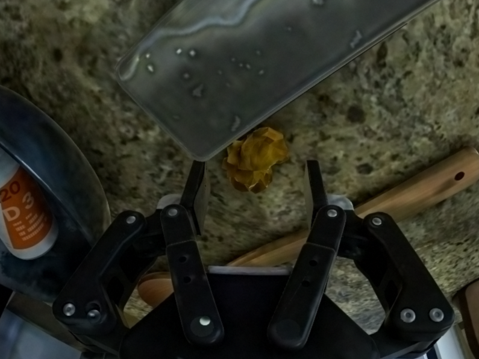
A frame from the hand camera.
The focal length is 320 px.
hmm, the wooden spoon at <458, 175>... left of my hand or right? right
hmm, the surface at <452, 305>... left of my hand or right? right
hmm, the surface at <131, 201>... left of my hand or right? left
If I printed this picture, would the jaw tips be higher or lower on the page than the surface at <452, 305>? higher
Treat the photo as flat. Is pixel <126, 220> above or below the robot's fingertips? below
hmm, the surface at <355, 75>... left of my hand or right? right
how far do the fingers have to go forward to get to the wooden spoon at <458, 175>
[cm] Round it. 1 centimeter
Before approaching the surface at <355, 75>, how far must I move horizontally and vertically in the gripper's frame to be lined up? 5.3 cm to the right; 5.0 cm up
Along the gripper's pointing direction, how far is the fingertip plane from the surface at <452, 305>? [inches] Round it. 1 inch
